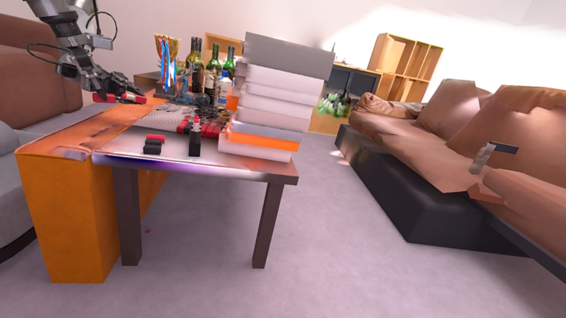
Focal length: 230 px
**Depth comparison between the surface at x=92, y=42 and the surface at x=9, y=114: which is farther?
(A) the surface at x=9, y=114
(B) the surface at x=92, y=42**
(A) the surface at x=9, y=114

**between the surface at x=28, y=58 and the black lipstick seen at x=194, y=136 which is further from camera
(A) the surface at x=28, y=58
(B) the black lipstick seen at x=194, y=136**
(A) the surface at x=28, y=58

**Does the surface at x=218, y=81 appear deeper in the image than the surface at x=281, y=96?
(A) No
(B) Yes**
(B) Yes

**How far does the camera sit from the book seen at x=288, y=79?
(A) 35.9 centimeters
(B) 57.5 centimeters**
(B) 57.5 centimeters

